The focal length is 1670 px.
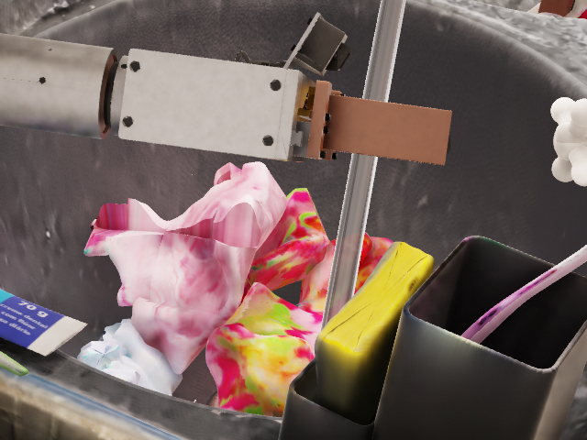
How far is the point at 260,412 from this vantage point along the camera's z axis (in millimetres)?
1078

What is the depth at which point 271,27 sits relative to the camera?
3.973 ft

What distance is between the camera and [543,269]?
775mm

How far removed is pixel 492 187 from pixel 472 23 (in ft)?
0.39

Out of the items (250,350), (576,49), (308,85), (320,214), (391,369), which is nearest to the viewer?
(391,369)

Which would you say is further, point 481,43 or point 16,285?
point 481,43

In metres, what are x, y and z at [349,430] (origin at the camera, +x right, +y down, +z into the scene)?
(0.026, 0.097, 0.771)

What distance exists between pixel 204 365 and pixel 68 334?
0.32m

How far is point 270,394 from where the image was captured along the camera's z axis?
1.07 m

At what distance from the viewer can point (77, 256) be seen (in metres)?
1.17

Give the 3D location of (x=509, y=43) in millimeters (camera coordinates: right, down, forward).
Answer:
(151, -123, 1166)

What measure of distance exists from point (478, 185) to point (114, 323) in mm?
277

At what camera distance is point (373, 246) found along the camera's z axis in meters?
1.17

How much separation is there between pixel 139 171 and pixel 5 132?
0.434 ft

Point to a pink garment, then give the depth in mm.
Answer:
(182, 295), 1110 mm

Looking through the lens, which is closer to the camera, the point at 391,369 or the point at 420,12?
the point at 391,369

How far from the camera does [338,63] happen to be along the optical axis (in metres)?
0.86

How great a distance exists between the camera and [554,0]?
1.33 m
